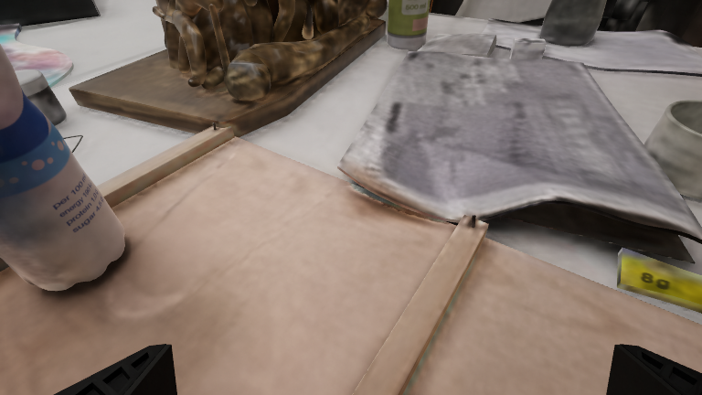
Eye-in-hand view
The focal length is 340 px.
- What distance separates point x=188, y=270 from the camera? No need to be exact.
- 10 inches
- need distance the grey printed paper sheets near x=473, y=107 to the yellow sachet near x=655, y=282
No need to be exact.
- 10 inches
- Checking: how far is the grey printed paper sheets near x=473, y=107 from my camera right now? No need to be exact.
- 16 inches
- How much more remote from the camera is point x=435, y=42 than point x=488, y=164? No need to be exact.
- 10 inches
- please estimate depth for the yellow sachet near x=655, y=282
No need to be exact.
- 9 inches
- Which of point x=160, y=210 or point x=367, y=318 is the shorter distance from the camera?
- point x=367, y=318
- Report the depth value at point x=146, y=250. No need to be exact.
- 10 inches
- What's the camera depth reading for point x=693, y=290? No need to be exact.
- 9 inches
